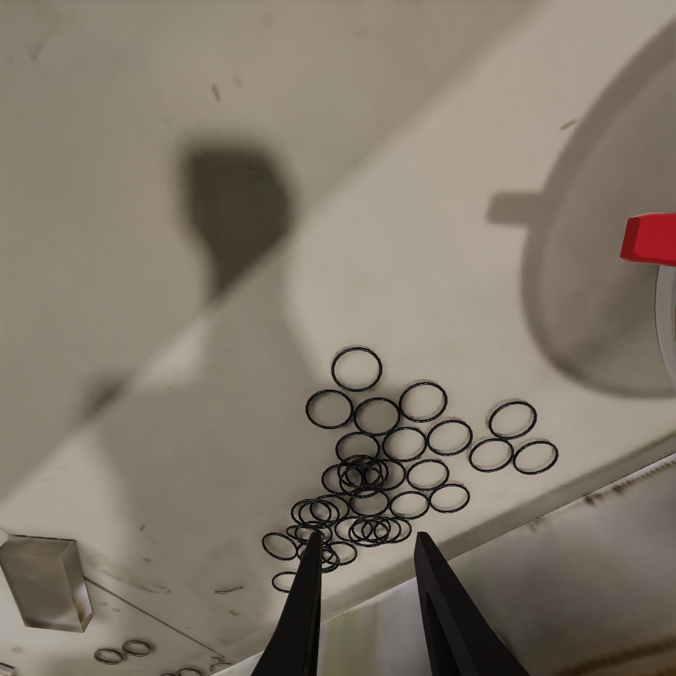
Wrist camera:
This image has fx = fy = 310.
1. Is the rectangular block sitting left or right of the fingertips?
left
2. Please tell me how far I should go up or down in the gripper frame to center on the rectangular block. (in centimetres) A rough figure will do. Leave out the unit. Use signs: + is down.
+6
3. Lateral shift needed to align the end effector with pixel (174, 144)? (in centimetres) A rough figure will do. Leave out the unit. Positive means right.
-6
4. Along the line the hand is pointing, how far ahead of the fingertips does pixel (515, 296) lie? (in centimetres) A rough figure will do. Leave out the unit.
4
